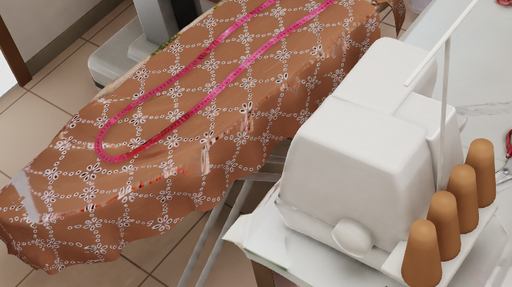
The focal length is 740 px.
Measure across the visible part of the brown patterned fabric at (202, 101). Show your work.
Real size ~ 36.3 cm
Endpoints: (163, 49), (255, 171)
Size in pixels = sqrt((255 - 163)**2 + (171 - 49)**2) = 153 px
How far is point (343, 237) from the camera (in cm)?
107.5
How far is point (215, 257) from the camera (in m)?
2.002
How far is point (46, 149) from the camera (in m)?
1.608
